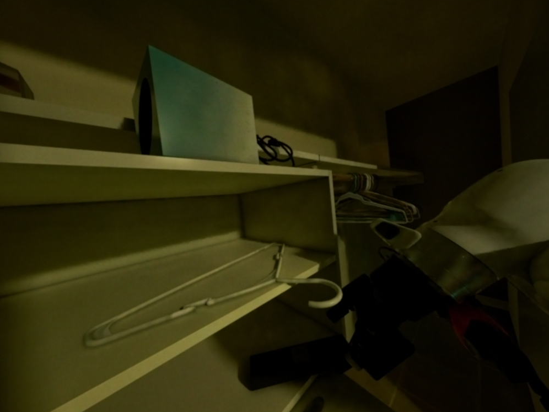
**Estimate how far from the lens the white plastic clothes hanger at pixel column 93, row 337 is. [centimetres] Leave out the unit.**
17.7

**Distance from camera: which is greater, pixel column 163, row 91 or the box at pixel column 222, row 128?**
box at pixel column 222, row 128

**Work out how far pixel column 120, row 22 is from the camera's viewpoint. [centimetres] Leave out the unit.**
47.5

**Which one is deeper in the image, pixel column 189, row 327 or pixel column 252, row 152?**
pixel column 252, row 152

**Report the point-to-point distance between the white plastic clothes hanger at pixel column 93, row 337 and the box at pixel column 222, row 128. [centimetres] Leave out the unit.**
27.5

